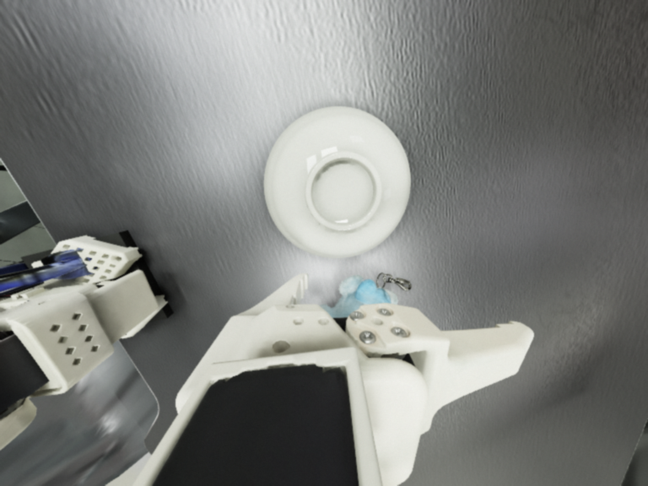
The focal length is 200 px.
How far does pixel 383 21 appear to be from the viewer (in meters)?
0.15

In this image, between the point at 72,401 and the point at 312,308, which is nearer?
the point at 312,308

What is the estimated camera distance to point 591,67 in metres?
0.17

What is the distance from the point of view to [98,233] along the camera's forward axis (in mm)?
195

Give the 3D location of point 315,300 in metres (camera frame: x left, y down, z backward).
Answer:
(0.009, 0.066, -0.225)

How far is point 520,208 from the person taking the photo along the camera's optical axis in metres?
0.20

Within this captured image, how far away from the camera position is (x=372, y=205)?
0.14m

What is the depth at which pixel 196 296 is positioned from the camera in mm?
219

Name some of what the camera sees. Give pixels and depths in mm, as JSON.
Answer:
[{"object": "white bowl", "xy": [346, 208], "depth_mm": 147}]

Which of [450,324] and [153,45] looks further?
[450,324]

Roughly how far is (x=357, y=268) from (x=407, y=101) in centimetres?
16.0

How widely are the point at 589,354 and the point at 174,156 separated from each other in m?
0.54

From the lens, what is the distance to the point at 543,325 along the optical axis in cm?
24.4

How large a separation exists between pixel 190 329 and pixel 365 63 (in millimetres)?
321

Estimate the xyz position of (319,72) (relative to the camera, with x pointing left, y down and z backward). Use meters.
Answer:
(0.004, -0.139, -0.162)

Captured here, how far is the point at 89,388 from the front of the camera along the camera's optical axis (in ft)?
1.88

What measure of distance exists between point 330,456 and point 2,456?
1194mm

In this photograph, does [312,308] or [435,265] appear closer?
[312,308]
